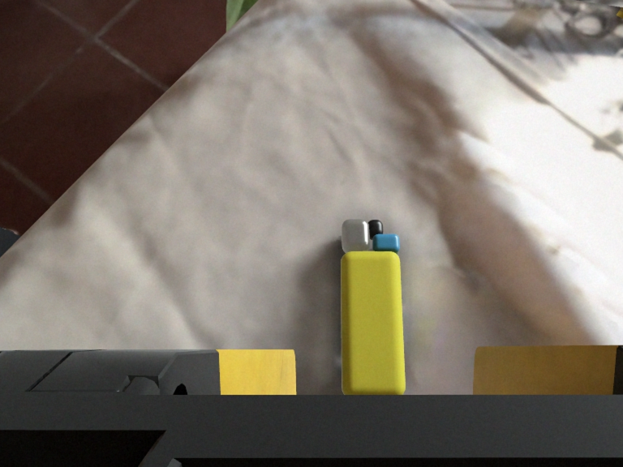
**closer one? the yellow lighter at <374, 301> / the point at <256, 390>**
the point at <256, 390>

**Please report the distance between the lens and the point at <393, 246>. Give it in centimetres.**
approx. 17.3 cm

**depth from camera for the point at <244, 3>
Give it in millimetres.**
approx. 598 mm

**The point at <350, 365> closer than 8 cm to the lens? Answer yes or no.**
no

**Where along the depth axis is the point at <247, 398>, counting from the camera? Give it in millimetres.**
approx. 39 mm

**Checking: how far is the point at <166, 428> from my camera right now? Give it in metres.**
approx. 0.035 m

